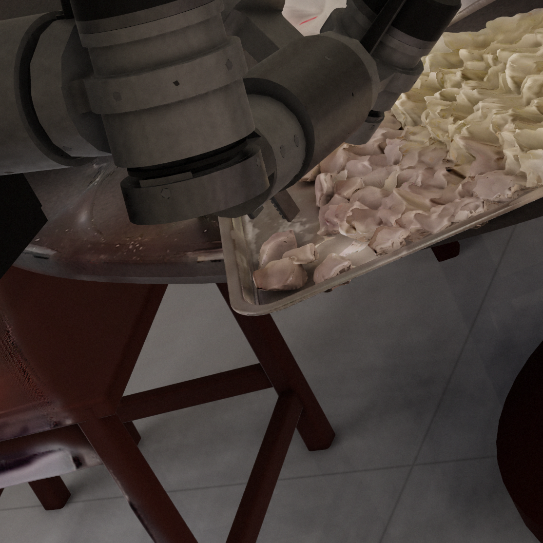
<question>depth of the folded dumpling located at (343, 186)
Roughly is fine.</question>
<answer>approx. 1.8 m</answer>
<question>depth of point (403, 152)
Roughly is fine.</question>
<answer>approx. 1.7 m</answer>
<question>depth of point (385, 471)
Roughly is fine.</question>
<answer>approx. 2.8 m</answer>
